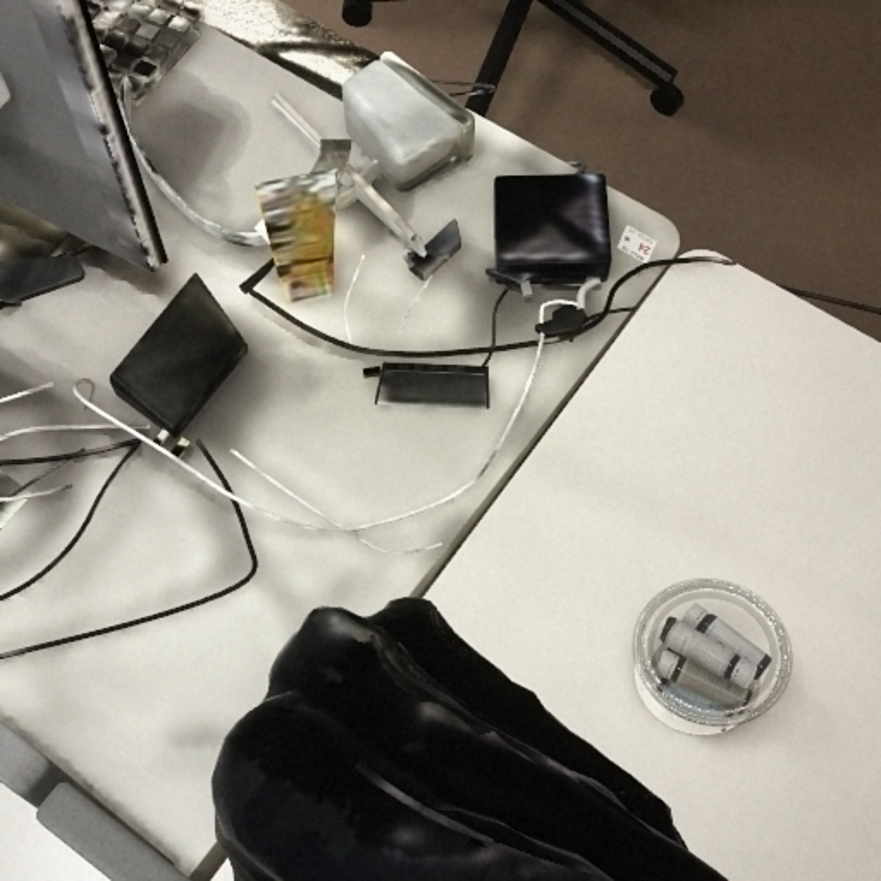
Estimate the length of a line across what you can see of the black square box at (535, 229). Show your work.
Real size ≈ 11.4 cm
Edges: (494, 231), (608, 228)
Apparent size = √((608 − 494)² + (231 − 228)²) = 114 px
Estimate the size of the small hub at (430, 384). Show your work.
Real size ≈ 10.3 cm
Edges: (378, 383), (488, 387)
Apparent size = √((488 − 378)² + (387 − 383)²) = 110 px
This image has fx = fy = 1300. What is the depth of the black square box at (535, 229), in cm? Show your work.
Depth = focal length × real size ÷ apparent size = 1300 × 11.4 ÷ 114 = 130.0 cm
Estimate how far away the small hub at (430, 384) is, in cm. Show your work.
Depth = focal length × real size ÷ apparent size = 1300 × 10.3 ÷ 110 = 121.7 cm
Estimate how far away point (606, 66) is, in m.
2.37
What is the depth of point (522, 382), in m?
1.25
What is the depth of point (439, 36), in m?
2.40
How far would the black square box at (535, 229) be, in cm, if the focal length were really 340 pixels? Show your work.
Depth = focal length × real size ÷ apparent size = 340 × 11.4 ÷ 114 = 34.0 cm
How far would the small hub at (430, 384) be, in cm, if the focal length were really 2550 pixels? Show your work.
Depth = focal length × real size ÷ apparent size = 2550 × 10.3 ÷ 110 = 238.8 cm
